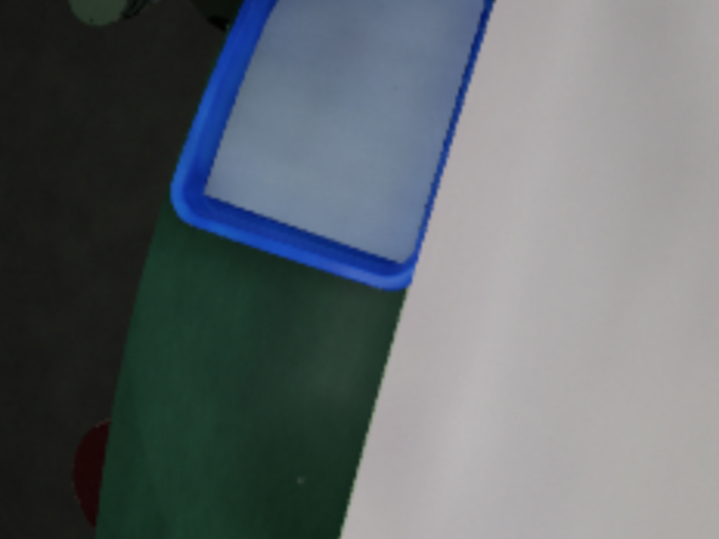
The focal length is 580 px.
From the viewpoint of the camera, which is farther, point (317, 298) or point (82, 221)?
point (82, 221)

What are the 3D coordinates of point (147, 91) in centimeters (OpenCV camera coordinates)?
(-65.5, -51.3, 160.6)

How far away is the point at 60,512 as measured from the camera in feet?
5.23

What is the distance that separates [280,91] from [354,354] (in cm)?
35.0

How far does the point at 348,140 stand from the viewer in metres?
0.71

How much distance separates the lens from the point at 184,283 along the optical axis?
2.473ft

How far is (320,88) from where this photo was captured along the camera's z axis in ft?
2.36

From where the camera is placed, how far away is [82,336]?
1.60 meters

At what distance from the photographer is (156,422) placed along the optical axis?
29.66 inches

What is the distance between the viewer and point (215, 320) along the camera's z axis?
29.27 inches

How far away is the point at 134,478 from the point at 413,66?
0.69 meters

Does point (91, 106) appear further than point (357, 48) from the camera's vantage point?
Yes

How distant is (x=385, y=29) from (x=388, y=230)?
266 millimetres

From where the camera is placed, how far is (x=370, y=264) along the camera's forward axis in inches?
27.03

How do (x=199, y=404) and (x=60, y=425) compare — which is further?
(x=60, y=425)

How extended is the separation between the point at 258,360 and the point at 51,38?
1.62 m

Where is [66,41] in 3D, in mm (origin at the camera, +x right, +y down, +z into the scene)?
(-1022, -723, 1682)
